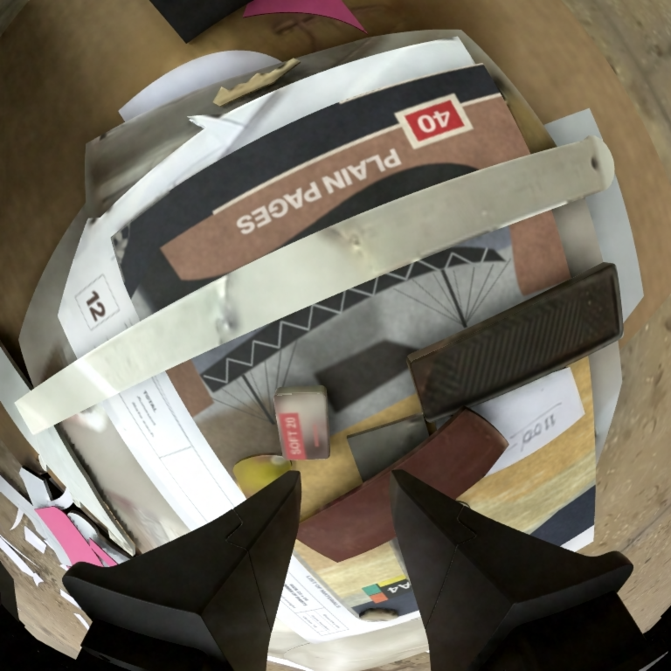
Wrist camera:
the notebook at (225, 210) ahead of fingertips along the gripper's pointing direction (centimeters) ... 3.7
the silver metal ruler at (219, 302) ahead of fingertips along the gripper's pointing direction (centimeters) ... 3.6
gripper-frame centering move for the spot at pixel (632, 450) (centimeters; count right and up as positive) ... [26.7, -8.5]
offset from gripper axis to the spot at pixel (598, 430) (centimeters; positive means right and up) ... [14.9, -2.0]
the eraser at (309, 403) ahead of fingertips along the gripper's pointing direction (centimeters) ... 2.8
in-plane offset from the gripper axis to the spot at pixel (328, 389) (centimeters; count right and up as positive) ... [-0.6, 1.7]
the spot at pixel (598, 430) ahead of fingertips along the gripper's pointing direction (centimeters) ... 4.4
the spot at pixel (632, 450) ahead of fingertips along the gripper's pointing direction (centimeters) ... 9.5
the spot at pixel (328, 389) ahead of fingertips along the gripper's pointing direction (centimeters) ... 3.7
